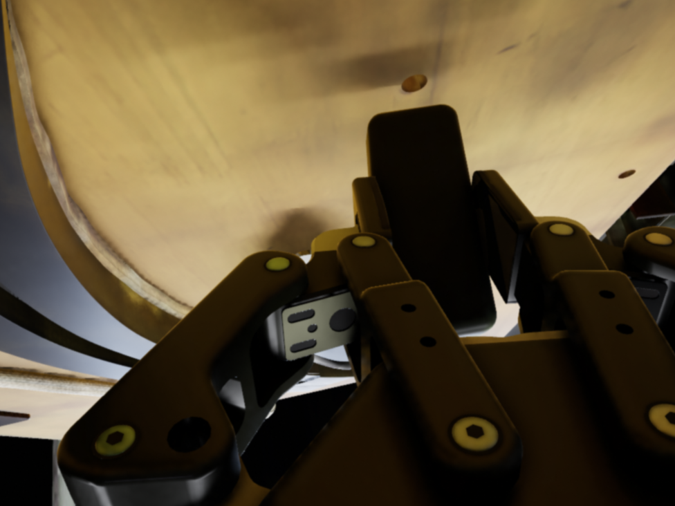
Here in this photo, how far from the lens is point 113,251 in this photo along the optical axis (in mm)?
254

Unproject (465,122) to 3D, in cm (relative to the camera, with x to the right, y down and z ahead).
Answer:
(5.1, -5.2, 22.1)

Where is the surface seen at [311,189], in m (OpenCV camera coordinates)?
(-0.011, -0.028, 0.246)

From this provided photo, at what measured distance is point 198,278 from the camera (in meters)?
0.317

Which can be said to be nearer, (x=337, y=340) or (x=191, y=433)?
(x=191, y=433)

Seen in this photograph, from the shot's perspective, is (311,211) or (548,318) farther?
(311,211)

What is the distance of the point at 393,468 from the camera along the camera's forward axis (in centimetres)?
7.4

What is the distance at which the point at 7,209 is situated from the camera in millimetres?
154

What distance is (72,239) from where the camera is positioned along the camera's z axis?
208 millimetres

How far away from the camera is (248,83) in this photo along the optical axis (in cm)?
17.4

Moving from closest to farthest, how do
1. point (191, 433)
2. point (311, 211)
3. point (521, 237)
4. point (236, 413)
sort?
1. point (191, 433)
2. point (236, 413)
3. point (521, 237)
4. point (311, 211)

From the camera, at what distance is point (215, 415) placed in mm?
79

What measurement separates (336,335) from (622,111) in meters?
0.187

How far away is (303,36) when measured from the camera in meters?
0.160

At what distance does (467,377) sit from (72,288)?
181 millimetres

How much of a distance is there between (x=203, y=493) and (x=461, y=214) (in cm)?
10.8

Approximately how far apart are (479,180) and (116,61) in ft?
0.346
